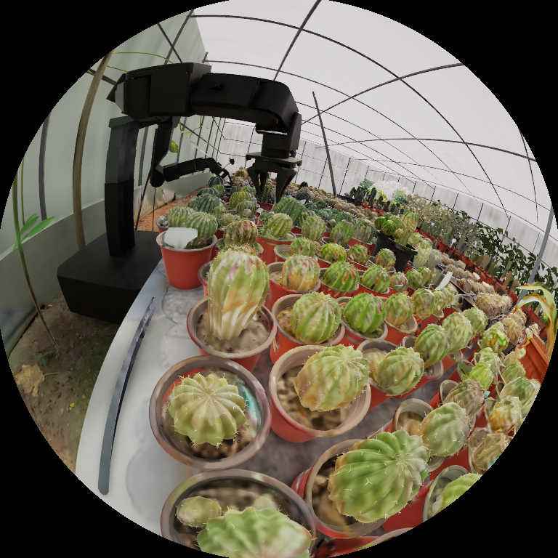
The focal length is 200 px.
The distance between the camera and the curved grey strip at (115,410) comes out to 12.5cm.
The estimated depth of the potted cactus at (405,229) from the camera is 54.7cm.
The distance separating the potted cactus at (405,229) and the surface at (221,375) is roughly 66.9cm.
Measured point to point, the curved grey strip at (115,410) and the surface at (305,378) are 21.2cm apart.
